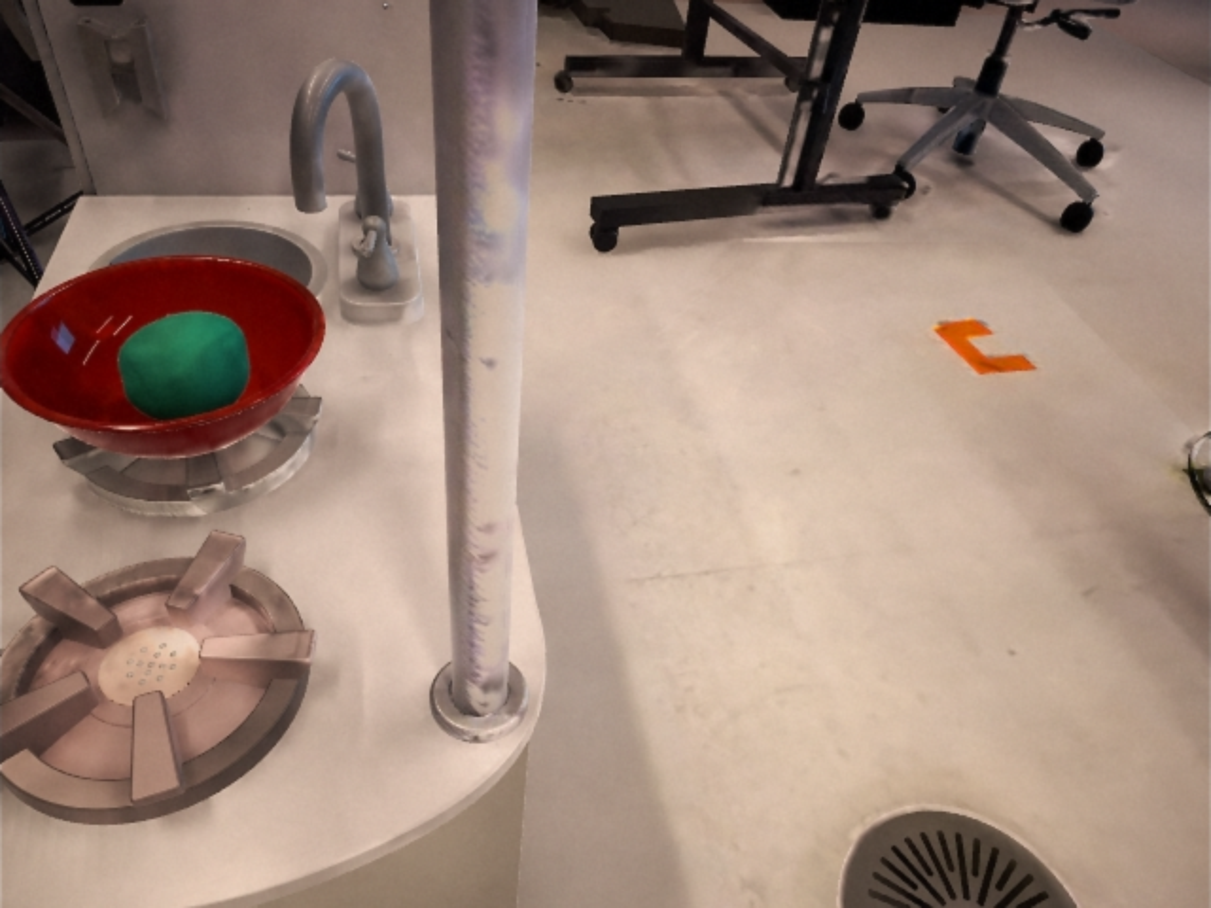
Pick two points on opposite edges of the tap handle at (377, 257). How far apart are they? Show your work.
True span ≈ 5.2 cm
Edges: (377, 215), (377, 290)
Span in the image = 290 - 215 = 75 px
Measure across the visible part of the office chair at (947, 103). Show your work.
True span ≈ 49.1 cm
Edges: (859, 93), (1078, 118)
Span in the image = sqrt((1078 - 859)^2 + (118 - 93)^2) = 220 px
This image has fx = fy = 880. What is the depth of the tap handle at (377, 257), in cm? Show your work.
Distance from the camera = focal length * true span / span in the image = 880 * 5.2 / 75 = 61.0 cm
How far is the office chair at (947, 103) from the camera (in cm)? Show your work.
Distance from the camera = focal length * true span / span in the image = 880 * 49.1 / 220 = 196.4 cm
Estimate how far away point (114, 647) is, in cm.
39.5
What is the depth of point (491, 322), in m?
0.252
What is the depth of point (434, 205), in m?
0.762
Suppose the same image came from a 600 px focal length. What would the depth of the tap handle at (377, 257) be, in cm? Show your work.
Distance from the camera = focal length * true span / span in the image = 600 * 5.2 / 75 = 41.6 cm
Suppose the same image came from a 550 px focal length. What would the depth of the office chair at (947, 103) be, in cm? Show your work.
Distance from the camera = focal length * true span / span in the image = 550 * 49.1 / 220 = 122.8 cm
